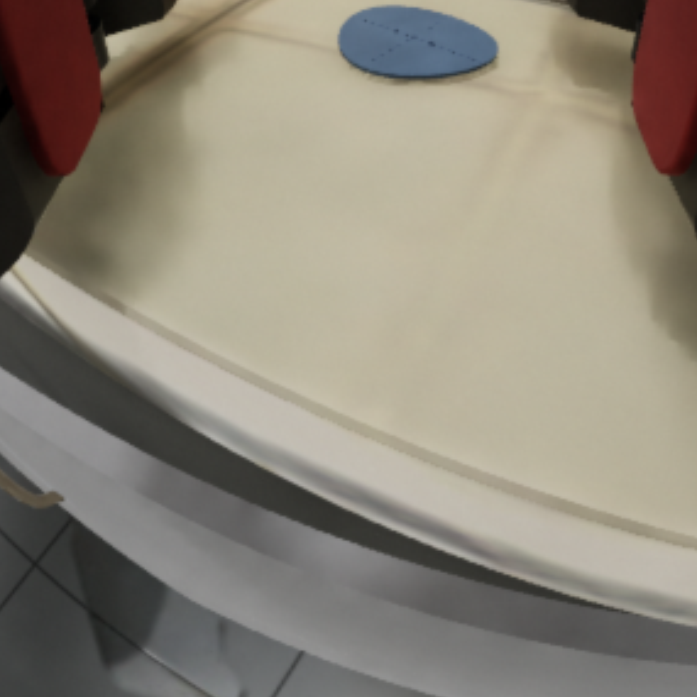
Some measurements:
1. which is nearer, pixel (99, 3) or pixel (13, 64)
pixel (13, 64)
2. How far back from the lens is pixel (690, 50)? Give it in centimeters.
5.8 centimetres
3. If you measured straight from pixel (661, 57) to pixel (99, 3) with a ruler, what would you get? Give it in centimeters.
11.3 centimetres
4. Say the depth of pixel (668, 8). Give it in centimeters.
6.3 centimetres
